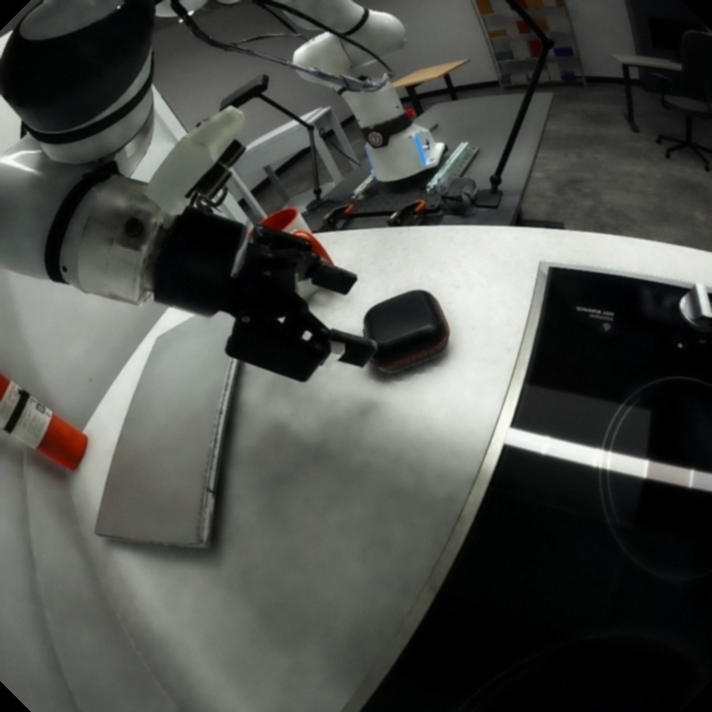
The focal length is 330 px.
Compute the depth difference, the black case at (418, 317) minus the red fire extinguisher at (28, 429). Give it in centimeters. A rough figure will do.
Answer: -9 centimetres
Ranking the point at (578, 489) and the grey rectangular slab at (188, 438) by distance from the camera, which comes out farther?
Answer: the grey rectangular slab at (188, 438)
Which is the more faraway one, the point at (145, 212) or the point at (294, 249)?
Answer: the point at (294, 249)
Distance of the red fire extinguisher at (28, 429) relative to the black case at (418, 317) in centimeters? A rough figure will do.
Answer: 64 centimetres
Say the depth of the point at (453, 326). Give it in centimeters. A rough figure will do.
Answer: 29 centimetres
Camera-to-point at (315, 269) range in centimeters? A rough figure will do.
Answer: 29 centimetres
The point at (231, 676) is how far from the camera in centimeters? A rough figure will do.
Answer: 16 centimetres
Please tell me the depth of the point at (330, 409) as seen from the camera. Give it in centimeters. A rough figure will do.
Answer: 30 centimetres
